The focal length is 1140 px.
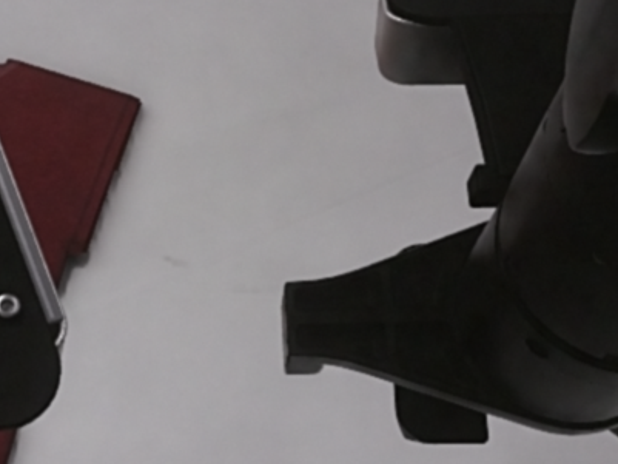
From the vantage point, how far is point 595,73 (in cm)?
16.0

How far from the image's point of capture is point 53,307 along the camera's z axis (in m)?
0.246

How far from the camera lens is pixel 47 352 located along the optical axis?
0.782ft

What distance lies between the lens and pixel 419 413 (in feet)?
1.013

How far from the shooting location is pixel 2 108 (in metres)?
0.626

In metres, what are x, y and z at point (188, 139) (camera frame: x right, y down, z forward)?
(-0.067, -0.052, 0.629)

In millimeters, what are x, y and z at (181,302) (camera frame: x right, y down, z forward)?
(-62, 34, 547)

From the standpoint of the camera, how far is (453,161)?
0.627m

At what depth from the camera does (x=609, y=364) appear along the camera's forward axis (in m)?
0.245

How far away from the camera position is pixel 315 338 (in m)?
0.295

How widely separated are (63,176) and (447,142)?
0.212m

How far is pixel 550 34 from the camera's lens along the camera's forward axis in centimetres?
28.2

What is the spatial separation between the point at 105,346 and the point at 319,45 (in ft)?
0.846

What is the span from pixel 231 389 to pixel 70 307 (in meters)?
0.091

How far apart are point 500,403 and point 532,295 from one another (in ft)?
0.183

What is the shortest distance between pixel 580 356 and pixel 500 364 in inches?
1.31

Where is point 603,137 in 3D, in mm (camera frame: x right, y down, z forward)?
(41, -13, 163)
